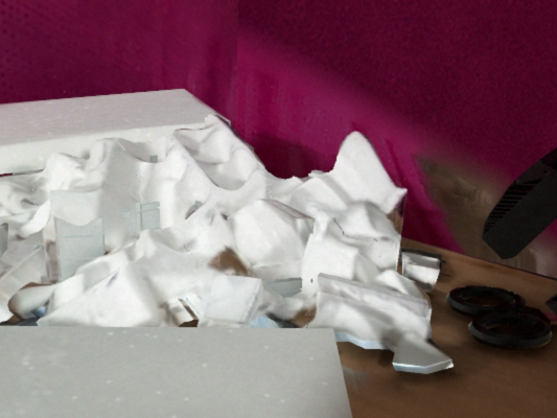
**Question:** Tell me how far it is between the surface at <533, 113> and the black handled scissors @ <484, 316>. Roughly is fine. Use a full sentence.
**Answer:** The real-world distance between the surface at <533, 113> and the black handled scissors @ <484, 316> is approximately 95 cm.

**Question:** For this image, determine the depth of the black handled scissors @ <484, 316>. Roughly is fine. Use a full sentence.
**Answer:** From the viewpoint of this photo, the black handled scissors @ <484, 316> are 36 cm away.

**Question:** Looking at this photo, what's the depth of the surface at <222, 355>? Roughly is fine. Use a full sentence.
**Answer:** The camera's distance to the surface at <222, 355> comes out to 28 cm.

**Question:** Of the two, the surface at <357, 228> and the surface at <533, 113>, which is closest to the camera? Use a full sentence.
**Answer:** Between the surface at <357, 228> and the surface at <533, 113>, the lens is nearest to the surface at <357, 228>.

